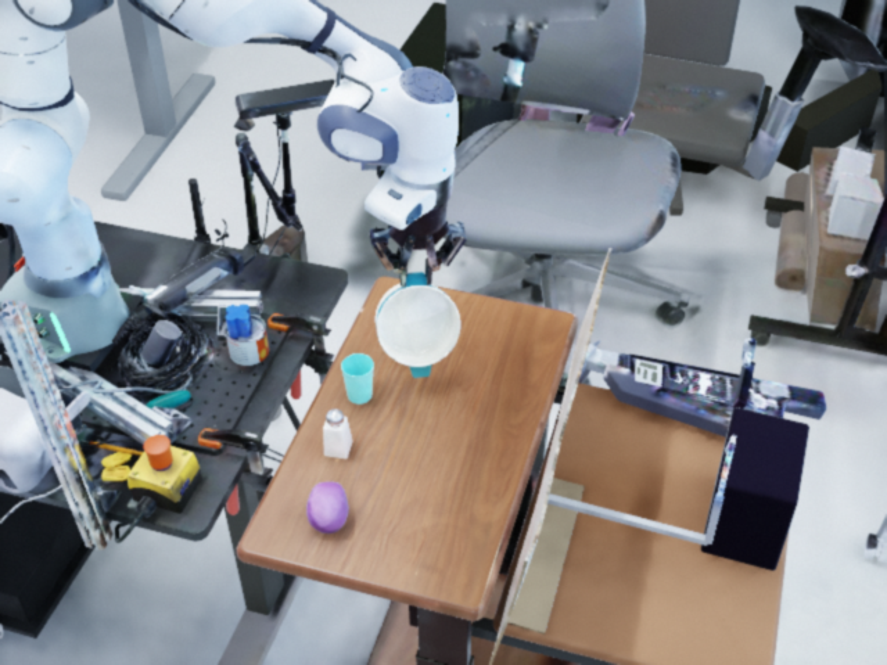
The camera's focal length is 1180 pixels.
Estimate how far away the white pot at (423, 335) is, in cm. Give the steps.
Real size ~ 13.0 cm
Opposite edges: (385, 295), (448, 354)
Size in the image = sqrt((448 - 385)**2 + (354 - 295)**2) = 86 px
Depth = focal length * real size / size in the image = 1180 * 13.0 / 86 = 178.4 cm
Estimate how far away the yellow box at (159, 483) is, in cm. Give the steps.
Real size ~ 10.3 cm
Opposite edges: (143, 512), (179, 449)
Size in the image = sqrt((179 - 143)**2 + (512 - 449)**2) = 73 px
Depth = focal length * real size / size in the image = 1180 * 10.3 / 73 = 166.5 cm
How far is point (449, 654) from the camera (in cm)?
168.3
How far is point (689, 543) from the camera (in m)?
1.738
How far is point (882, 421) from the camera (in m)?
2.778
